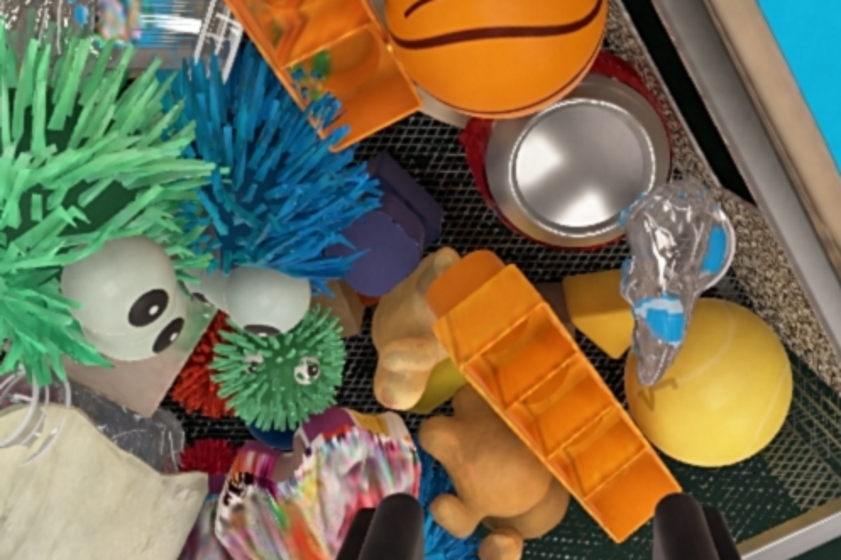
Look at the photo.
Operator: What forward distance along the approach axis separates the fingertips from the orange block at pixel (594,432)?
Robot: Approx. 14.4 centimeters
Operator: how far to strafe and how far to raise or lower to aim at the grey mesh bin at pixel (750,154)
Robot: Right: 5.7 centimeters, up: 6.4 centimeters
Operator: Looking at this frame, should the TCP go left to align with the spot at pixel (687,389)? Reply YES or NO.
Robot: NO
Operator: Quick one: fingertip distance to the crushed clear plastic bottle at pixel (662,232)?
Robot: Approx. 10.1 centimeters
